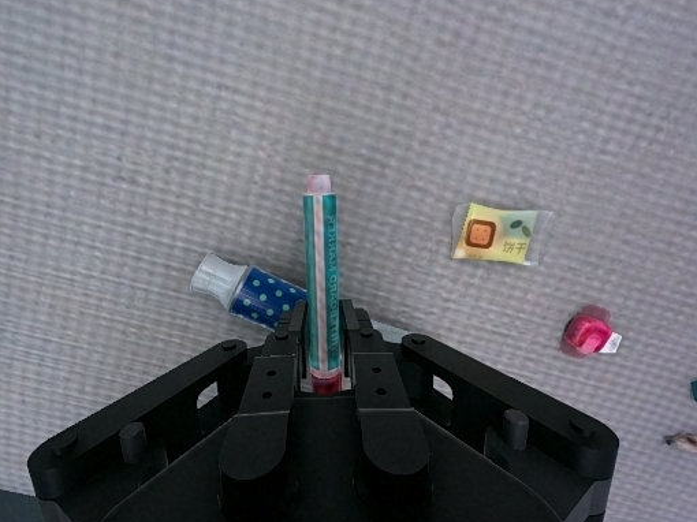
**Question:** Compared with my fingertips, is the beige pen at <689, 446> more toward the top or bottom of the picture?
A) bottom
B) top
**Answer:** A)

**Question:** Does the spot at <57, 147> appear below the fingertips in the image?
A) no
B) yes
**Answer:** A)

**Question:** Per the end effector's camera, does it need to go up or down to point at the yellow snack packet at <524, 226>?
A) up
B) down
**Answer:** A)

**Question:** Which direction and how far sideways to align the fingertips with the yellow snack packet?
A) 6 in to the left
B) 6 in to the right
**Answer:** B)

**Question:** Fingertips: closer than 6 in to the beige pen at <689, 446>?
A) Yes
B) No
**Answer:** B)

